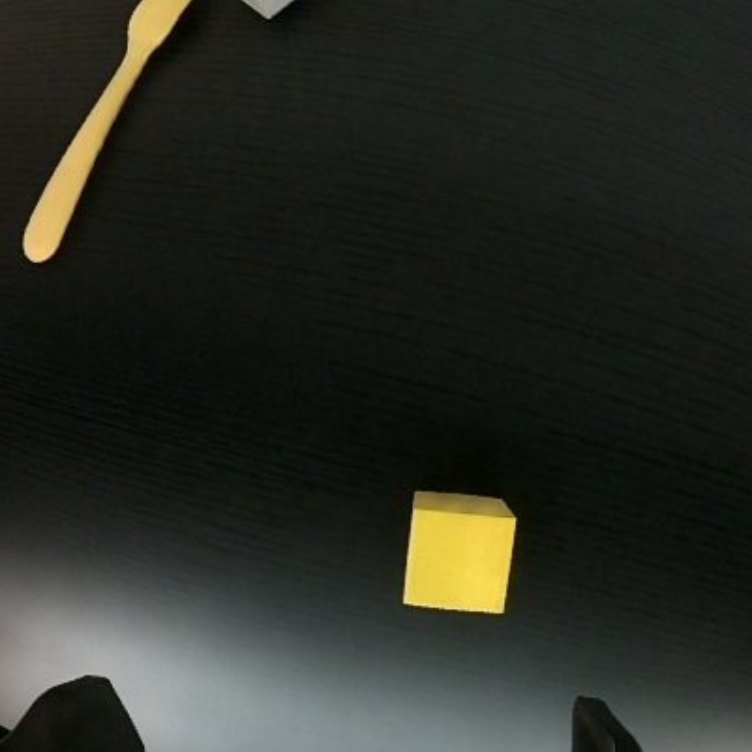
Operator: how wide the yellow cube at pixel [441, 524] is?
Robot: 0.034m
